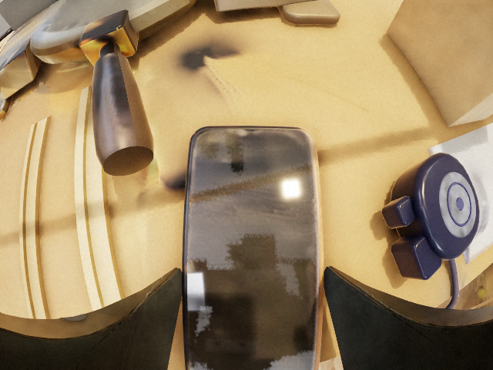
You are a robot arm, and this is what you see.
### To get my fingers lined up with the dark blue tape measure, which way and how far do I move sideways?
0.112 metres to the right.

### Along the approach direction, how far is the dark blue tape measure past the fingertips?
Approximately 0.008 metres.

